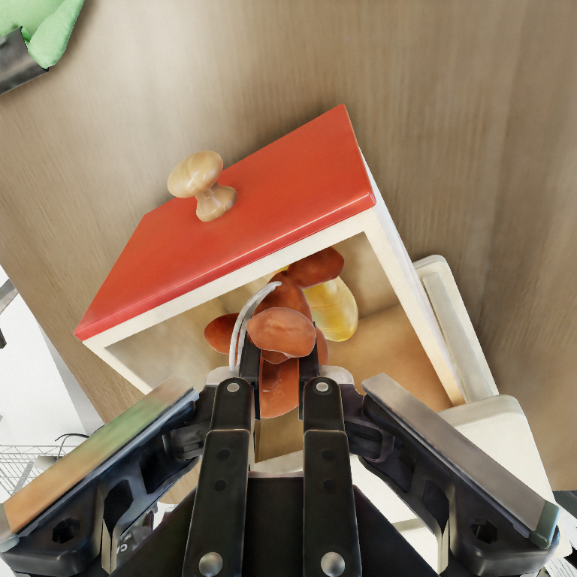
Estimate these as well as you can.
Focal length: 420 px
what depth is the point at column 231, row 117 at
19.6 centimetres.
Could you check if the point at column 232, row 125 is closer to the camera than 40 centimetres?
Yes.
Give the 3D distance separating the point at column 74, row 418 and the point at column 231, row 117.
170.6 centimetres.
